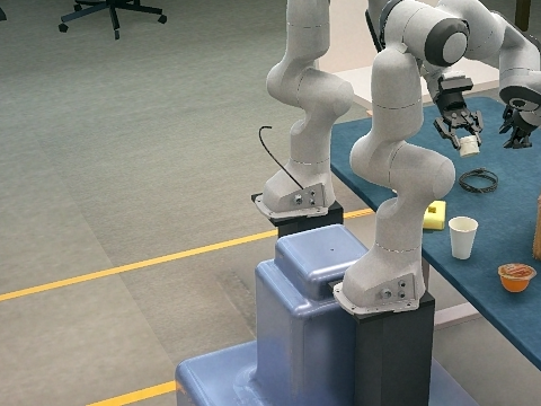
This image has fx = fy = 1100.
Q1. Could you estimate how far the spot at pixel (76, 333) is from the camera (centimetres)? Just the number.
A1. 383

Q2. Find the distance between the orange jelly cup at (513, 277) and the camera. Answer in centimetres. Just the number.
A2. 260

Q3. does the spot at pixel (71, 293) sit closer to the lens than the spot at pixel (496, 257) does
Write 1 for yes and 0 for no.
A3. 0

Q4. Does the black cable at (487, 188) fall at a range of less than 500 cm from the camera? Write 1 for yes and 0 for no.
A4. 1

Q5. What depth does the camera see the white paper cup at (467, 226) at (centimetres)? Just the number.
A5. 279

